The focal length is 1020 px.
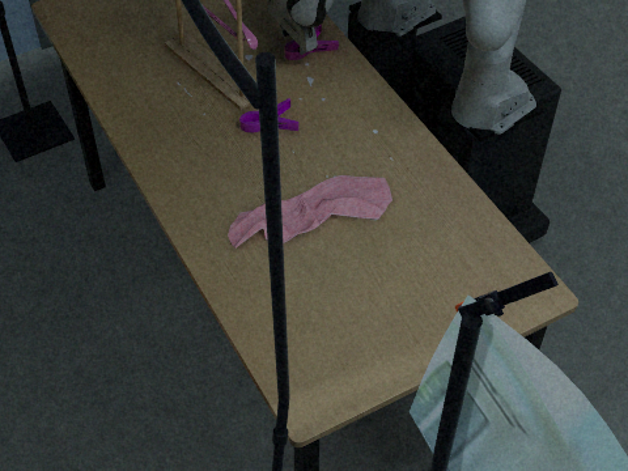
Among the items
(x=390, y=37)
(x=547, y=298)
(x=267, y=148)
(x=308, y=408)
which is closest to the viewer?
(x=267, y=148)

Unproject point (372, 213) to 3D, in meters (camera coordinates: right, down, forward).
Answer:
(0.137, -0.051, 2.385)

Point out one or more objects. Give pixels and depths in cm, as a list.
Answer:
- pink towel [364,195]: 242.4 cm

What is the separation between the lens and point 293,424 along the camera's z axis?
203.9cm

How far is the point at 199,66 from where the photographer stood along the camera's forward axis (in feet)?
8.87

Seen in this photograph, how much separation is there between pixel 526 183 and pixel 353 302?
3.463 feet

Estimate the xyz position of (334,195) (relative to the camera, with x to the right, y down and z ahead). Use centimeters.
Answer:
(4.8, -9.5, 242.5)

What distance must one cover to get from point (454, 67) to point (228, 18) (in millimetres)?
651

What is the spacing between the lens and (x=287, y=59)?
274.3cm

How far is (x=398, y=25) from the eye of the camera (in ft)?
9.22

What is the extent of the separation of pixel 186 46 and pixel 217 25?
0.13 metres

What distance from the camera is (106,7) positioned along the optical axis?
2879 millimetres

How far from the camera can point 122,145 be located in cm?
253.1

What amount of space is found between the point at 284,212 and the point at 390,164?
30.5 centimetres

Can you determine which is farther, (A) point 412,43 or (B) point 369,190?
(A) point 412,43

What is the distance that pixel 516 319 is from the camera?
2.21m

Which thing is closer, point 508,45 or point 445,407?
point 445,407

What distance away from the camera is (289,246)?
233.0cm
